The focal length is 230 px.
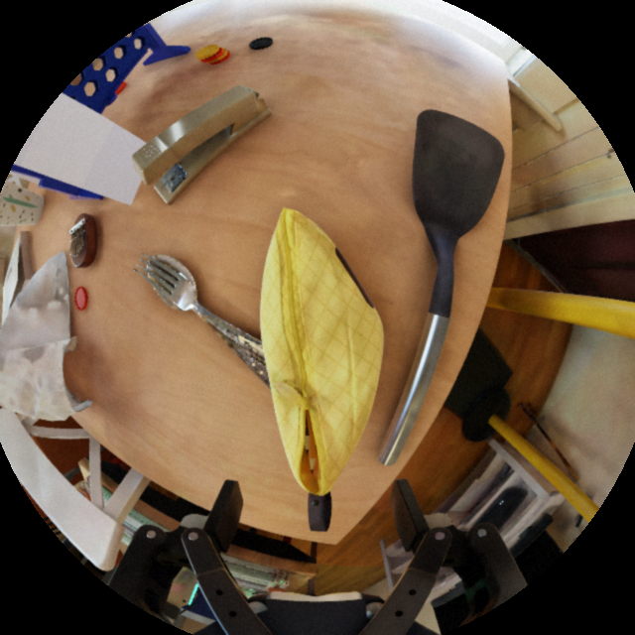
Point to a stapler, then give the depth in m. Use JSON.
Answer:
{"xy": [194, 141], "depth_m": 0.142}

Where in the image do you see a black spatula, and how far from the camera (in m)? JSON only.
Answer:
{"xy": [461, 190], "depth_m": 0.160}

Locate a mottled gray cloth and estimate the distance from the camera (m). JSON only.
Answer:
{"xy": [57, 337], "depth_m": 0.175}

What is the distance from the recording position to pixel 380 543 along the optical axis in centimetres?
114.1

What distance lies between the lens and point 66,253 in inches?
7.50

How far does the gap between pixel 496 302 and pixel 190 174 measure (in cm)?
74.4

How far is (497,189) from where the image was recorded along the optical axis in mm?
177

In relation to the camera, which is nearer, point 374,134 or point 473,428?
point 374,134

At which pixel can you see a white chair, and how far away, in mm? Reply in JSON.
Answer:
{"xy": [125, 495], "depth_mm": 217}

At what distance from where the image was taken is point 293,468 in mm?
143

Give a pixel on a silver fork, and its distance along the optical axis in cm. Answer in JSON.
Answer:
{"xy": [184, 289], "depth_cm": 18.8}

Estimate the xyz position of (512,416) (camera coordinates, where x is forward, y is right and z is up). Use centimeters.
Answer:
(101.2, 121.1, -61.3)

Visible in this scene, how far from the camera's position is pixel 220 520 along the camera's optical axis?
0.227 ft

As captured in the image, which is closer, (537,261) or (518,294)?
(518,294)

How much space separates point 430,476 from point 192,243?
1558mm

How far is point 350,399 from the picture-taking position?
15.0 cm

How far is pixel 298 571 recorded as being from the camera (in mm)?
285

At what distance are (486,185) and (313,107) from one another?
0.605ft

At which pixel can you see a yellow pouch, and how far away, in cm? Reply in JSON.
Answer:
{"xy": [313, 306], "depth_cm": 14.4}

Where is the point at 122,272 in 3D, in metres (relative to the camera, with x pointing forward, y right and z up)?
(0.194, -0.217, 0.050)

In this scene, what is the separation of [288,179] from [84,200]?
301 mm

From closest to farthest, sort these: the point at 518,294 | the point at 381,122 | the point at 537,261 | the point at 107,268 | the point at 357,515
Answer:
the point at 381,122 → the point at 107,268 → the point at 357,515 → the point at 518,294 → the point at 537,261

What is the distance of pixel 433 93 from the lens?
162 mm
